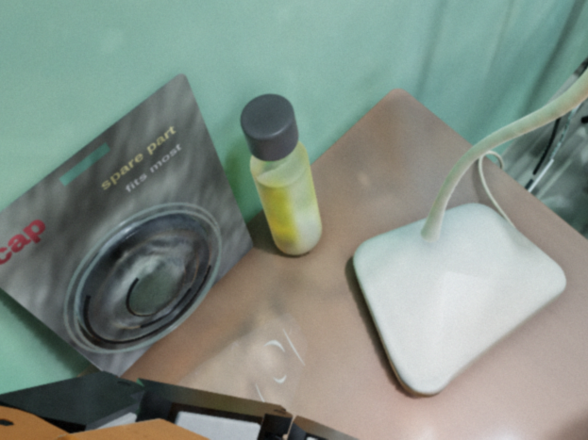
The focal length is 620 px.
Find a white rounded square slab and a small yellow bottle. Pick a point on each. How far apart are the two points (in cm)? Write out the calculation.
White rounded square slab: at (461, 309), depth ≈ 39.5 cm
Small yellow bottle: at (293, 216), depth ≈ 39.6 cm
Gap in the image plane ≈ 12.3 cm
Depth gap = 39.6 - 39.5 = 0.1 cm
Total distance = sqrt(gap in the image plane^2 + depth gap^2) = sqrt(12.3^2 + 0.1^2) = 12.3 cm
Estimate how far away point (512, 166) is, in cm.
126.9
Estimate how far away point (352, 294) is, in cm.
43.0
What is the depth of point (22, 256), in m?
0.286
